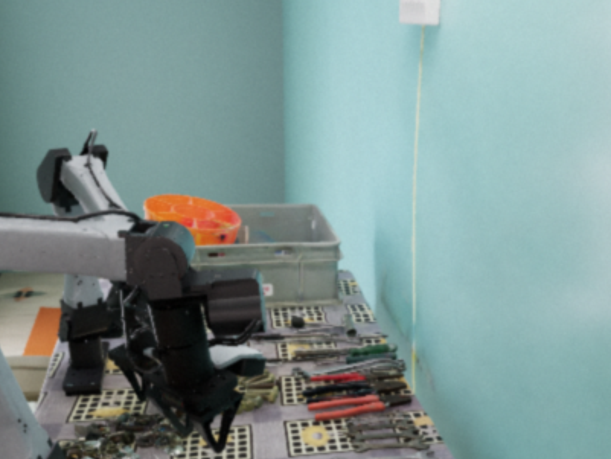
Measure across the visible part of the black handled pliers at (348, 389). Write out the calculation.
Actual span ≈ 21.2 cm
Endpoints: (301, 395), (406, 382)
Apparent span = √((406 - 301)² + (395 - 382)²) = 106 px
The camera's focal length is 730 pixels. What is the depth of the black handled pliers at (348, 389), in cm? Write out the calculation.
Distance = focal length × actual span / apparent span = 730 × 21.2 / 106 = 146.0 cm
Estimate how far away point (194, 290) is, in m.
0.795
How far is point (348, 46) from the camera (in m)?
2.270
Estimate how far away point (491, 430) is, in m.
1.295
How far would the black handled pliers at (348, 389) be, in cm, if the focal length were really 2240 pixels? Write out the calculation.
Distance = focal length × actual span / apparent span = 2240 × 21.2 / 106 = 448.0 cm
